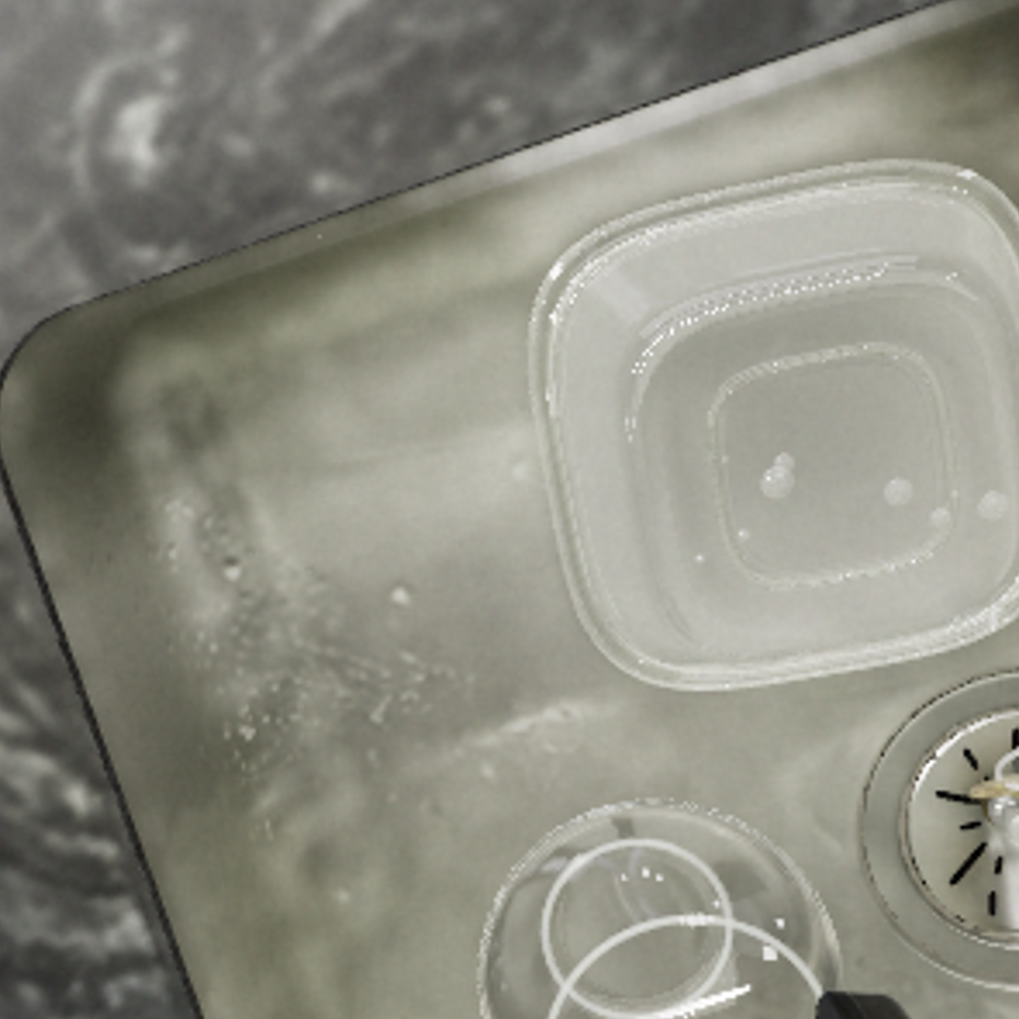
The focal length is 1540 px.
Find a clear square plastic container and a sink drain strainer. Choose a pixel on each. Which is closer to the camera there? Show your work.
Clear square plastic container: at (796, 430), depth ≈ 46.1 cm
Sink drain strainer: at (1003, 875), depth ≈ 56.3 cm
Depths: 46.1 < 56.3
Closer: clear square plastic container
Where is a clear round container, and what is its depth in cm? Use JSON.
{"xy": [630, 965], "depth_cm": 55.5}
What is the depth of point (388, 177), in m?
0.384
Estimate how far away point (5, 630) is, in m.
0.416
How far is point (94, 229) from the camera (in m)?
0.395
